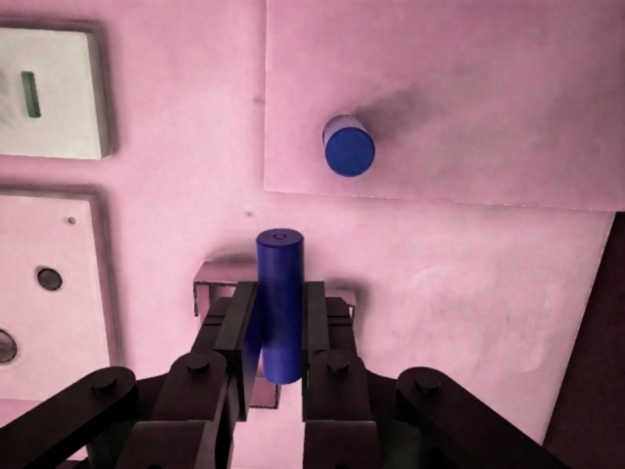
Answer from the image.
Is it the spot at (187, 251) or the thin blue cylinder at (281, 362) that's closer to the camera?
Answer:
thin blue cylinder at (281, 362)
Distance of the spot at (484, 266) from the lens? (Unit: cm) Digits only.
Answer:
20.0
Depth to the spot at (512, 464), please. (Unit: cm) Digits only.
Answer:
7.2
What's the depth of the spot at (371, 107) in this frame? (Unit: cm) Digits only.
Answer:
16.2
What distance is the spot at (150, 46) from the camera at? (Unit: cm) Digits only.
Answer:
16.9
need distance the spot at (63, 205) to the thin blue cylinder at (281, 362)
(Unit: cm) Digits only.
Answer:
11.9
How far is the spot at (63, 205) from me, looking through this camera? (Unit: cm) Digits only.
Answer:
18.4
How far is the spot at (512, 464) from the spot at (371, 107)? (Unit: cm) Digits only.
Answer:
12.4
